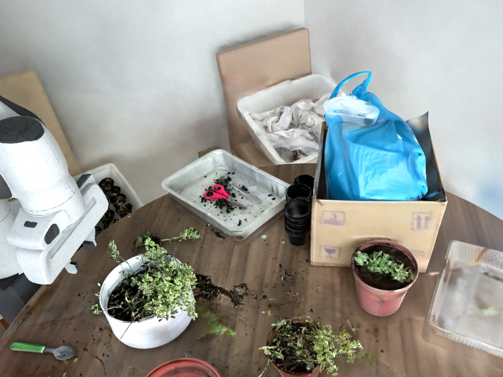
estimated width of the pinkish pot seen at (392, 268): 12.0 cm.
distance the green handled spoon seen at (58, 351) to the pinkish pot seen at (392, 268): 66.6 cm.
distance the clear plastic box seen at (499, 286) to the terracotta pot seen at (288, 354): 47.9 cm.
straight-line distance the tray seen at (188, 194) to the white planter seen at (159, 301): 43.9 cm.
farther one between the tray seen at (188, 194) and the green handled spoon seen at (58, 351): The tray.
